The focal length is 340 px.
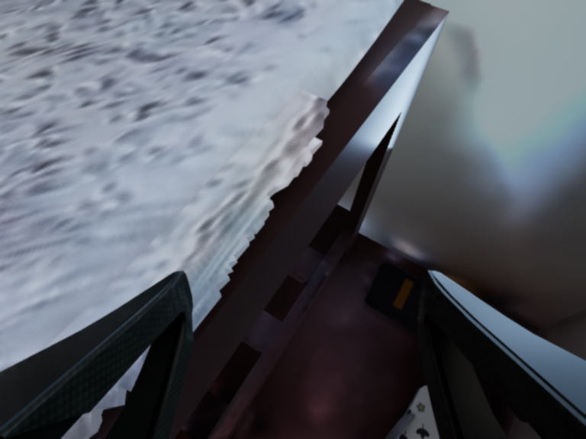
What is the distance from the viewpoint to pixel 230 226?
0.502 ft

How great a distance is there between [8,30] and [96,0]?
6.3 centimetres

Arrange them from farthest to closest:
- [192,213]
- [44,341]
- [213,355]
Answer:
[213,355]
[192,213]
[44,341]

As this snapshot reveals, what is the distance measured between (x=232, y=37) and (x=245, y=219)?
0.142 metres

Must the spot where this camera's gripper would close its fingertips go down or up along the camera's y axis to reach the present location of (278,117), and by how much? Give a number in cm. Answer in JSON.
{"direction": "up", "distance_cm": 7.9}

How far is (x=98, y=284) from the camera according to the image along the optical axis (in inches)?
5.28

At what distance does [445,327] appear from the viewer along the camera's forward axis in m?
0.081

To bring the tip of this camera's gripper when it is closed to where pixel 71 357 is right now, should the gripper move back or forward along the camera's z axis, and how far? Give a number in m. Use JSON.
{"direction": "back", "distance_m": 0.043}

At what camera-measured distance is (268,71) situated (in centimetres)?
20.7

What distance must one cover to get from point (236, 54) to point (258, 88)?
3.9 cm

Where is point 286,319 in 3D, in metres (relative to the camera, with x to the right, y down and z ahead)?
(-0.009, 0.141, 0.475)

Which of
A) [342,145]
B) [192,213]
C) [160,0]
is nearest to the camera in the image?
[192,213]

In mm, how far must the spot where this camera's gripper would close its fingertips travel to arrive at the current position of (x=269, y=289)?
121

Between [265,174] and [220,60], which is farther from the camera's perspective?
[220,60]

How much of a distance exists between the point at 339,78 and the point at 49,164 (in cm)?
17.5

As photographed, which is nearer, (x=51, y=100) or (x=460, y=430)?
(x=460, y=430)

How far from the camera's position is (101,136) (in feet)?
0.560

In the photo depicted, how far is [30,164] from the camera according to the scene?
0.518 ft

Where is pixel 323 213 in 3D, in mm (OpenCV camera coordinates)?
(23, -4, 254)

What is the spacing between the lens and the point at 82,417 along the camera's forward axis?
0.111 meters

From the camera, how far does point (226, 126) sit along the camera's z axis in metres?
0.180

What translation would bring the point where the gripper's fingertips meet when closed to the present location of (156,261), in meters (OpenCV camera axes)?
(-0.060, -0.004, 0.041)

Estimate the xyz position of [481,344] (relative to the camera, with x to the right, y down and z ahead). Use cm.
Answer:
(3.6, 2.4, 6.6)

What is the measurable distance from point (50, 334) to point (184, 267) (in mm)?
52

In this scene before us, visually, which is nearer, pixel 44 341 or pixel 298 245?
pixel 44 341

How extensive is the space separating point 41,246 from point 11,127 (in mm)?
81

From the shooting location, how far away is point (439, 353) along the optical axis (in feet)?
0.292
